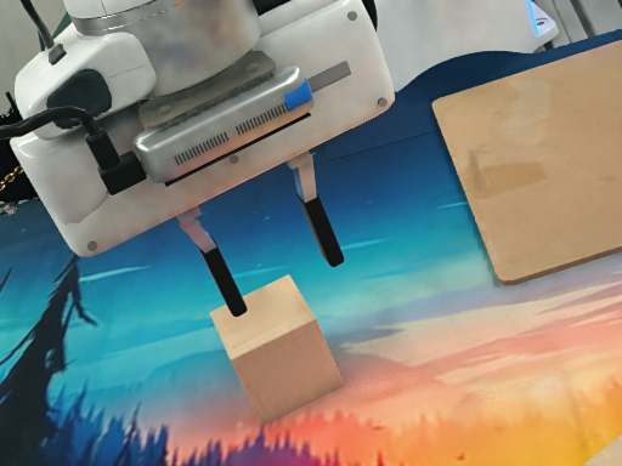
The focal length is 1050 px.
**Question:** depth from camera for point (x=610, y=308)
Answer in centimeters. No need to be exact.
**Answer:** The camera is 65 centimetres from point (x=610, y=308).

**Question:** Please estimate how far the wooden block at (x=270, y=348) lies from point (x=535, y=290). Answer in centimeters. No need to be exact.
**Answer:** That's roughly 18 centimetres.

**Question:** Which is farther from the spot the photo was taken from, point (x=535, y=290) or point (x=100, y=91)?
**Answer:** My answer is point (x=535, y=290).

